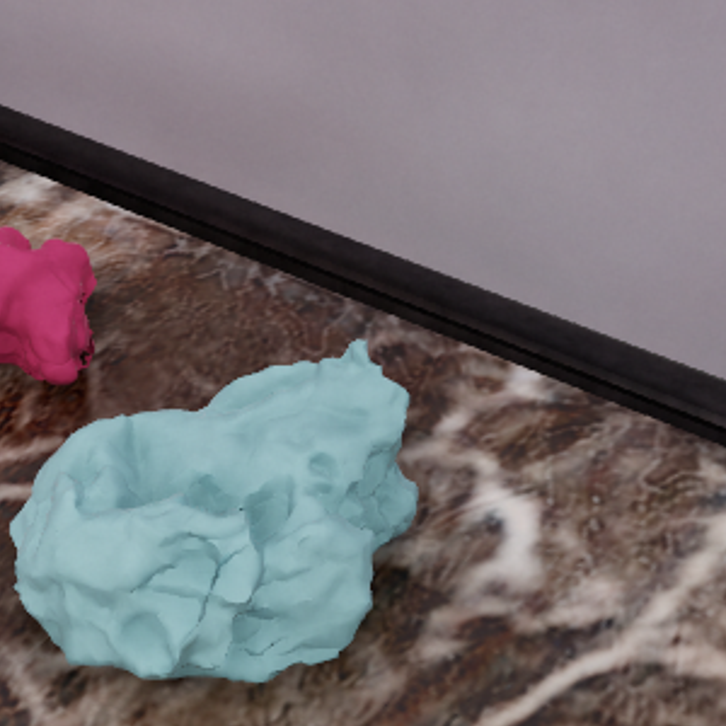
Query: How far does the camera sit from the spot at (x=81, y=480) in inches? Roughly is fine. Reply in plain English.
Result: Somewhere near 10 inches.
Query: How far does the camera sit from the light turquoise paper scrap at (x=252, y=485) in inches? Roughly is fine. Reply in plain English.
Result: Somewhere near 10 inches.
Query: How far does the camera sit from the spot at (x=366, y=577) in inches? Roughly is fine. Reply in plain English.
Result: Somewhere near 10 inches.
Query: How far does the camera sit from the spot at (x=267, y=456) in inches? Roughly is fine. Reply in plain English.
Result: Somewhere near 10 inches.
Query: How far does the camera sit from the spot at (x=647, y=552) in inches? Roughly is fine. Reply in plain English.
Result: Somewhere near 11 inches.
